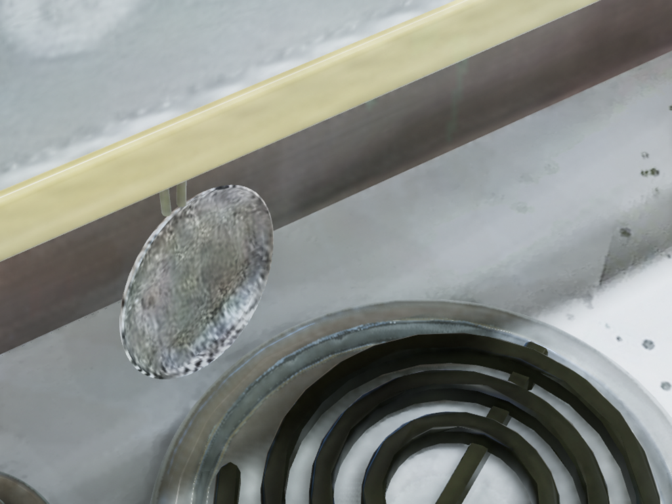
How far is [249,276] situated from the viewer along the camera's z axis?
1.289 feet

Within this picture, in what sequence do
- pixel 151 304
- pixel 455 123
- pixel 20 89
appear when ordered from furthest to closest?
pixel 455 123 → pixel 151 304 → pixel 20 89

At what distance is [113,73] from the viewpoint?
0.17 metres

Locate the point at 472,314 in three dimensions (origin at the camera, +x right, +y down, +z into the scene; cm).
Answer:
(3.5, 1.6, 45.3)

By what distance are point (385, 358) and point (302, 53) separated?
262mm

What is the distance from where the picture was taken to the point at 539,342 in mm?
449

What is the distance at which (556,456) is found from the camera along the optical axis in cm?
43.4

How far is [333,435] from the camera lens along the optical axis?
0.42m

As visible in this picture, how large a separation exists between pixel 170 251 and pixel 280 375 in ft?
0.27

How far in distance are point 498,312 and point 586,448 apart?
48mm

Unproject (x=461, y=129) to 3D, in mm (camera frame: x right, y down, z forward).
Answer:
(35, -34, 503)

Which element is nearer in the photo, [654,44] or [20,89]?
[20,89]

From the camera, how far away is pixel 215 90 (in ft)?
0.58

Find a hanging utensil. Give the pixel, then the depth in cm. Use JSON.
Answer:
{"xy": [171, 331], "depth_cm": 37.8}

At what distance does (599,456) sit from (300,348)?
78 mm

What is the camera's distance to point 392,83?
0.19 metres

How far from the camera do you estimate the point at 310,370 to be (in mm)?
448

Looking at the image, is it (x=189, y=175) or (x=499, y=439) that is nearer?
(x=189, y=175)
